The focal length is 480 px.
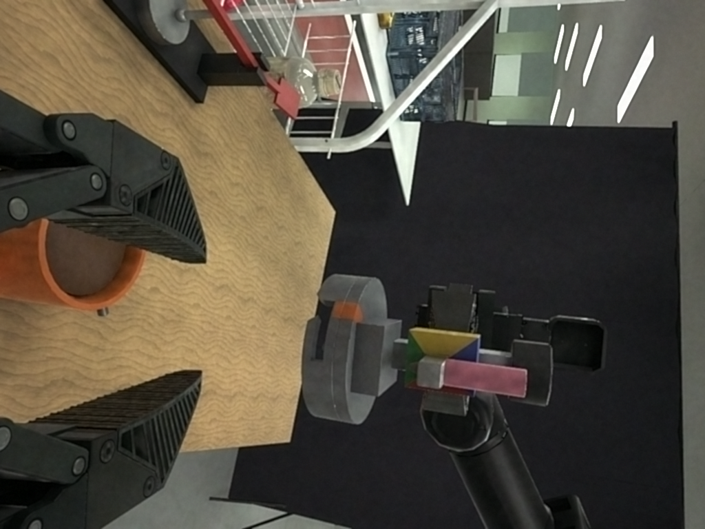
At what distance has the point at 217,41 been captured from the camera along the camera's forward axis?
441mm

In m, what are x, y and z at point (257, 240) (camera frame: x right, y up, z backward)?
(-0.111, 0.029, -0.556)

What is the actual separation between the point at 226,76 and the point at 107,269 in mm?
205

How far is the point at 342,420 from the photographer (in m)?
0.274

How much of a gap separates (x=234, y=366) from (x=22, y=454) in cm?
44.4

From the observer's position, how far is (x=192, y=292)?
0.440 meters

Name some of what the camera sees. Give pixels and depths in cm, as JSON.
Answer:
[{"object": "white wire rack", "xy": [291, 9], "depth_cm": 77.0}]

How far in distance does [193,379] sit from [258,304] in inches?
15.66

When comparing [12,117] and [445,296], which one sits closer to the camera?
[12,117]

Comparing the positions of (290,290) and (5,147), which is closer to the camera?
(5,147)

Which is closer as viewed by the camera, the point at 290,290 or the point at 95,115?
the point at 95,115

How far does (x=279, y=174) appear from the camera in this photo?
0.594 m

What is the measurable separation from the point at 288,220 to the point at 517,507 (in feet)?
1.433

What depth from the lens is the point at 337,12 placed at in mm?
757

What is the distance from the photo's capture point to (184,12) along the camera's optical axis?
13.63 inches

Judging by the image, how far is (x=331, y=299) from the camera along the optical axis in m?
0.266

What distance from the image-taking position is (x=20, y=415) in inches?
11.16

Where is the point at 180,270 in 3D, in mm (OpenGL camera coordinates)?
(-152, -5, -420)
